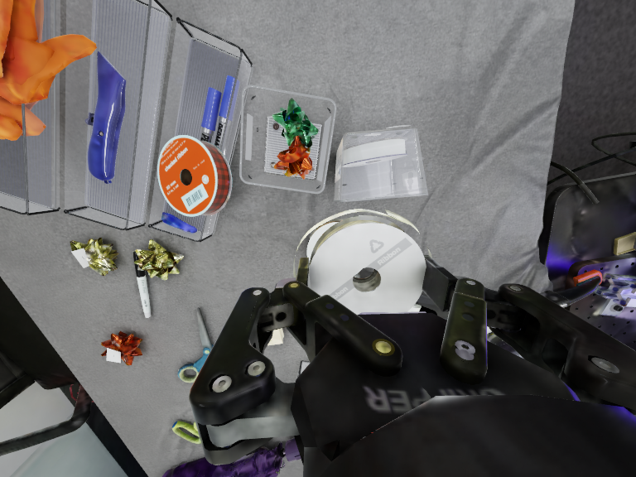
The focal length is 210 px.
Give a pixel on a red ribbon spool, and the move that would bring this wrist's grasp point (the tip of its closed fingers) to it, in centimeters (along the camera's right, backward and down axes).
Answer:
[190,167], offset (-19.3, -9.4, -10.6)

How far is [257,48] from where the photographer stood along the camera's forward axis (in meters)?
0.271

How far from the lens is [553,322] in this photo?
0.277 ft

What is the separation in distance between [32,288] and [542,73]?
0.867m

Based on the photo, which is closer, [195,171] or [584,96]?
[195,171]

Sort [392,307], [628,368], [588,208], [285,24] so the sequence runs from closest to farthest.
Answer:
1. [628,368]
2. [392,307]
3. [285,24]
4. [588,208]

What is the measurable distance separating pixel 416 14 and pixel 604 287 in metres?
0.532

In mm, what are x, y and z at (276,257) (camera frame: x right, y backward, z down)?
(-72, -362, 32)

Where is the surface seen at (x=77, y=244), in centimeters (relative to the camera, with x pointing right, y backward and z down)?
(-37.0, -32.6, 1.0)

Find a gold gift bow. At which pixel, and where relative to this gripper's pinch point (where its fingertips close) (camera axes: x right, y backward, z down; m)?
(166, 264), offset (-0.276, -0.168, 0.023)

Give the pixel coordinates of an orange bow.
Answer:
[291, 156]

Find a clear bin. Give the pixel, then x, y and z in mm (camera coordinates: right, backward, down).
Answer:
(360, 156), at (46, -231, -89)

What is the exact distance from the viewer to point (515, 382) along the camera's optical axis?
6.3 centimetres

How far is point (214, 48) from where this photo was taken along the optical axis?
0.270 m

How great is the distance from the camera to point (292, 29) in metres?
0.265

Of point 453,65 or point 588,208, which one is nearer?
point 453,65

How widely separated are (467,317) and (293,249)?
0.295 meters

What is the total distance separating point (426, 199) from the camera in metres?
0.333

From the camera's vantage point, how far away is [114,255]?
34.7cm

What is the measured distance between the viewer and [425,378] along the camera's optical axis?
64 mm

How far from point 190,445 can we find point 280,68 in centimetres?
80.2

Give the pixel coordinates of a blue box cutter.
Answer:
[107, 142]
